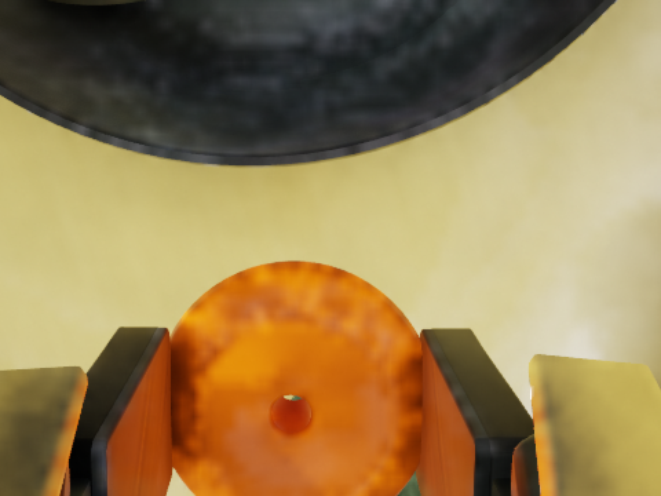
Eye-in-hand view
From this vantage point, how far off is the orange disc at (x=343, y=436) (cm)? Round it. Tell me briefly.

Estimated at 11 centimeters.

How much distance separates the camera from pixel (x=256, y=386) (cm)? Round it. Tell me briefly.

I'd estimate 11 centimeters.

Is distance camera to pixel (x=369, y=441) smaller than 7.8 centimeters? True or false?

False.

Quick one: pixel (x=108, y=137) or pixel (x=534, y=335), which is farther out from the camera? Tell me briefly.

Pixel (x=534, y=335) is more distant.

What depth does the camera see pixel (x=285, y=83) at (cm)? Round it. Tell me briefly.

Maybe 20 centimeters.

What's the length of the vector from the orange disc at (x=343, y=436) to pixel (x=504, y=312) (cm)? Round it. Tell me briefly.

Roughly 12 centimeters in a straight line.

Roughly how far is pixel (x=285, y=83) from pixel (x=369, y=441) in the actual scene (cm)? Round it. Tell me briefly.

Roughly 11 centimeters.

